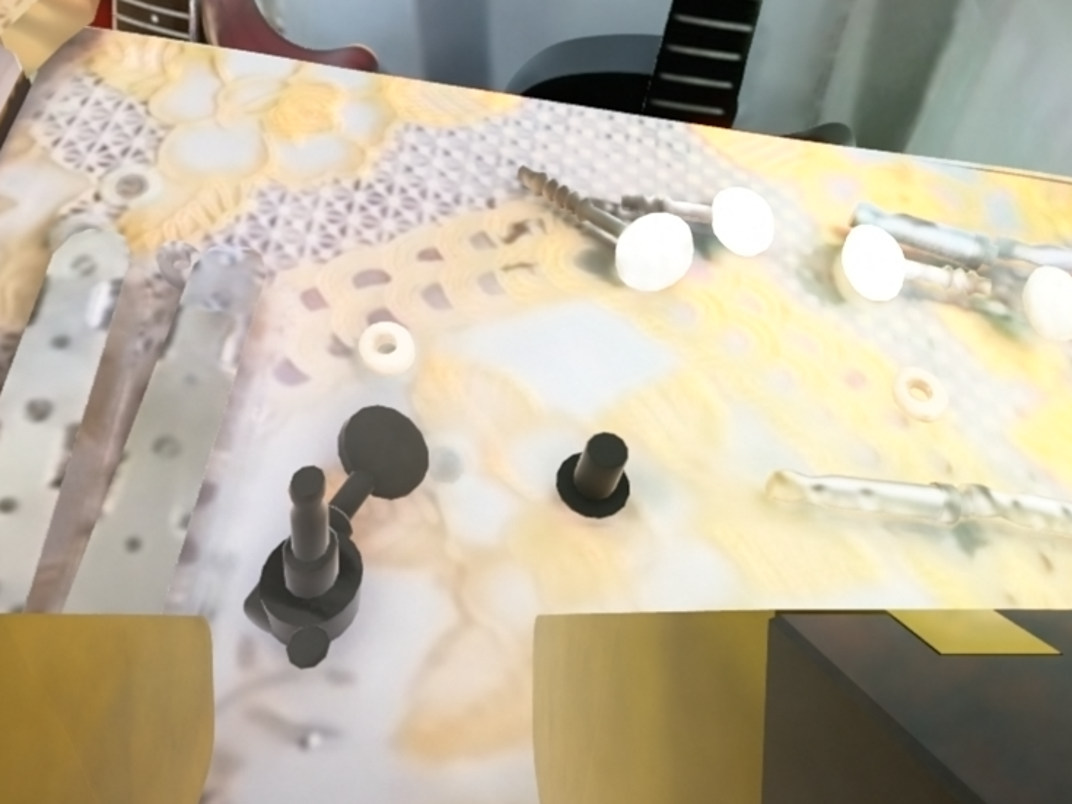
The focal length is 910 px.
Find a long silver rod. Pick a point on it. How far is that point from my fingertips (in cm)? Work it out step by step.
Where the fingertips would meet: at (373, 684), depth ≈ 8.9 cm
Long silver rod: at (905, 495), depth ≈ 17.1 cm
Ahead = object depth − fingertip depth = 17.1 − 8.9 = 8.2 cm
Right of the fingertips ≈ 9.2 cm
Down from the fingertips ≈ -0.7 cm
Total distance = √(ahead² + right² + down²) = √(8.2² + 9.2² + (-0.7)²) = 12.3 cm
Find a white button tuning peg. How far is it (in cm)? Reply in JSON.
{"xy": [667, 247], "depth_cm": 20.0}
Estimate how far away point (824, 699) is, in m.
0.025
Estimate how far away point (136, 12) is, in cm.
61.1
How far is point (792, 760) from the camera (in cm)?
2.8
